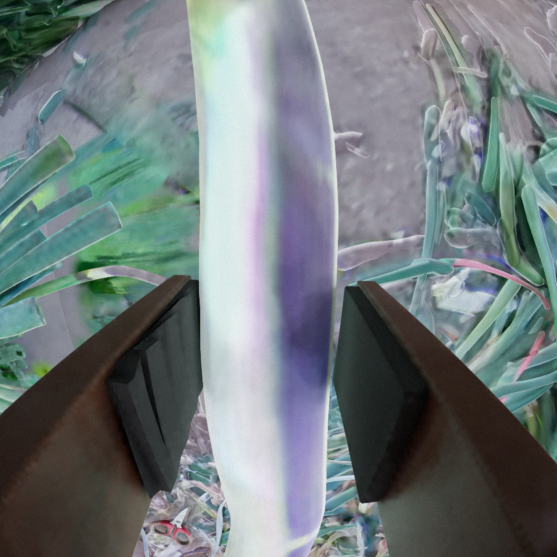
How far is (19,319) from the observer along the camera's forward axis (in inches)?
7.06

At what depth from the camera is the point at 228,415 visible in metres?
0.058

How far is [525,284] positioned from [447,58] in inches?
14.80

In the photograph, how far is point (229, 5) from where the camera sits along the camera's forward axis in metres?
0.040

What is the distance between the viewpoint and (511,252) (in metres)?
0.314

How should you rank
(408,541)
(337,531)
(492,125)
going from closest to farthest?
(408,541), (492,125), (337,531)

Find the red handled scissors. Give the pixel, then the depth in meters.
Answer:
(182, 529), 0.408 meters

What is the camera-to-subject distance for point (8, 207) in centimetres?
17.9

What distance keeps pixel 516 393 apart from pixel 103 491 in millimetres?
480

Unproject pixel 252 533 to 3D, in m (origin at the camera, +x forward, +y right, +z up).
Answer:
(0.074, -0.009, -0.091)

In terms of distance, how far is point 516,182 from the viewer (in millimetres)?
319

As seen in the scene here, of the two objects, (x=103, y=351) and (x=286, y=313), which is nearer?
(x=103, y=351)

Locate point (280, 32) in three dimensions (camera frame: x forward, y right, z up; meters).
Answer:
(0.043, 0.000, 0.049)

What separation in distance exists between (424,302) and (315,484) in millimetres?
350

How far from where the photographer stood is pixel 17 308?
0.583 feet

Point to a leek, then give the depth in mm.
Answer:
(294, 179), 49 mm

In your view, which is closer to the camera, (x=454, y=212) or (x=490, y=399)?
(x=490, y=399)

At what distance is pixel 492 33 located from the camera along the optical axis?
0.298 meters

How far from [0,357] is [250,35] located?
38.7 cm
